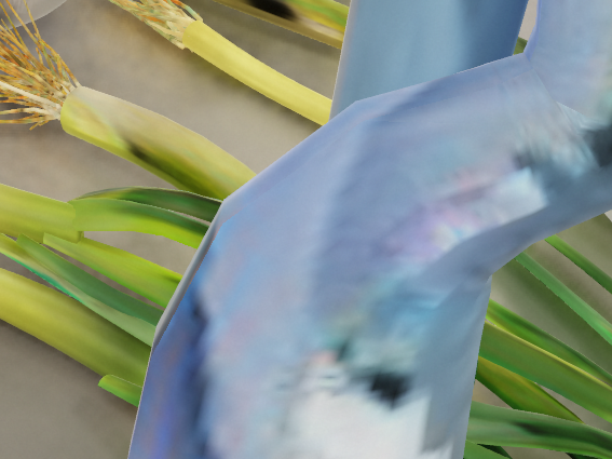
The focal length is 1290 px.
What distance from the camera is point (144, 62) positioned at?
687 mm

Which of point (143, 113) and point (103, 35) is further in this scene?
point (103, 35)

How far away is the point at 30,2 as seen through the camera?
2.138ft

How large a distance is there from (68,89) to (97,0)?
5.75 inches

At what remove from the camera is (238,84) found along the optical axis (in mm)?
683

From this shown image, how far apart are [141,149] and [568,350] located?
204 millimetres

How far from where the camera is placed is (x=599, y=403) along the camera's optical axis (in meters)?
0.46

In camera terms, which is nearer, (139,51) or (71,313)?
(71,313)

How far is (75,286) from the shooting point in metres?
0.50

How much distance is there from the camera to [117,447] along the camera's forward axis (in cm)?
47.7

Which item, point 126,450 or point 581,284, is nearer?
point 126,450

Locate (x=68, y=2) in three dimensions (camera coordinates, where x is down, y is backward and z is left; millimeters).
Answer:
(-128, -724, 134)

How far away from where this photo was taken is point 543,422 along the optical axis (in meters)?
0.42

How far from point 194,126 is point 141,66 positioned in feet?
0.20

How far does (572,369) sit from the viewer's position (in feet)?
1.54

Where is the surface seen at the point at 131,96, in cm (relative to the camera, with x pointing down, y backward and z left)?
(-6.8, -66.0, 9.0)
